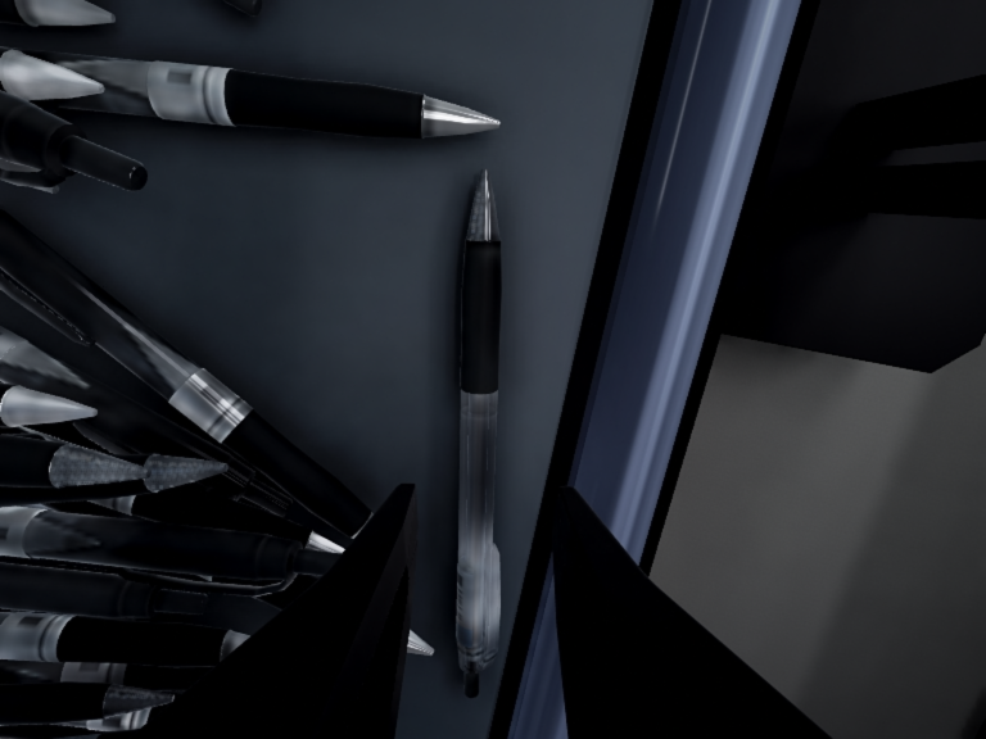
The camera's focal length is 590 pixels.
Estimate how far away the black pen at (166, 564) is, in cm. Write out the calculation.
Physical size ≈ 1.3 cm
Opposite edges: (164, 587), (171, 523)
Size in pixels = √((171 - 164)² + (587 - 523)²) = 64 px
Distance = focal length · physical size / size in pixels = 590 · 1.3 / 64 = 12.0 cm
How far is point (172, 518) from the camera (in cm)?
13.5
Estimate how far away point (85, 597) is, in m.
0.14
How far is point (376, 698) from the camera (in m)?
0.09
